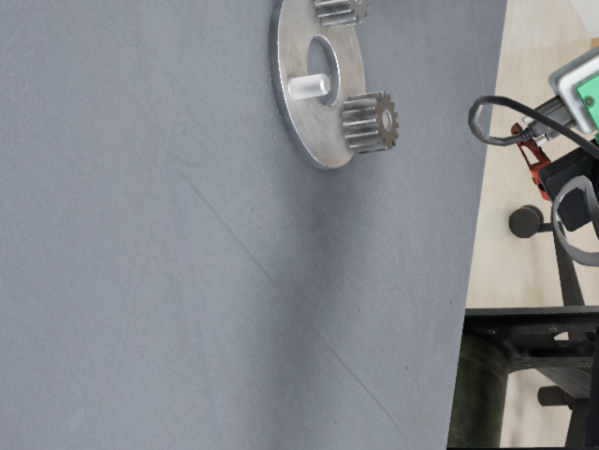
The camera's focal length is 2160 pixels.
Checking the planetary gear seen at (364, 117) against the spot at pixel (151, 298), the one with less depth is the spot at pixel (151, 298).
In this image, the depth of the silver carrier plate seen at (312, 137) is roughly 1.5 metres.
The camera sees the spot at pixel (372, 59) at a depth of 1.6 metres.
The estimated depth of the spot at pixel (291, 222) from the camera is 1.5 metres.
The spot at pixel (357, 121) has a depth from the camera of 1.5 metres.
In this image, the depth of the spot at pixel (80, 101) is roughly 1.2 metres.
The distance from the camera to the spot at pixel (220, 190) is 1.4 metres.
